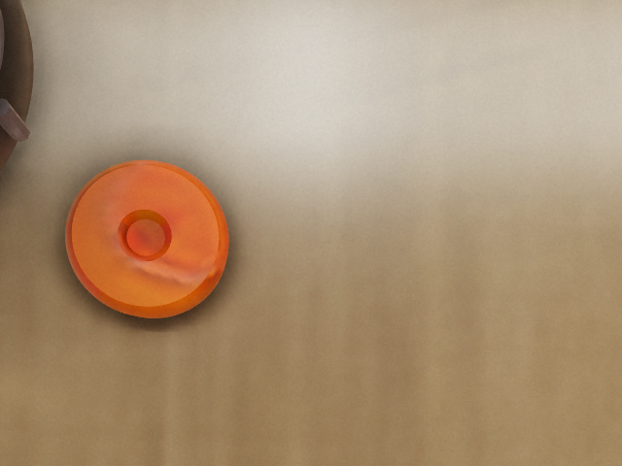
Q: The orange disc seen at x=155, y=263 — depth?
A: 22.2 cm
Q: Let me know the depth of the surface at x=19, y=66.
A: 20.5 cm
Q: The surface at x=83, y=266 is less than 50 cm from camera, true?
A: Yes
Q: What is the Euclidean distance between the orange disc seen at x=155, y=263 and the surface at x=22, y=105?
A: 4.8 cm
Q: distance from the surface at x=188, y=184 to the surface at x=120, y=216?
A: 1.8 cm
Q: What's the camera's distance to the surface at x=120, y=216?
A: 22.3 cm
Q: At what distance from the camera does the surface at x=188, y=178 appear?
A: 22.6 cm
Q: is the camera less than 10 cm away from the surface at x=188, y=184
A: No
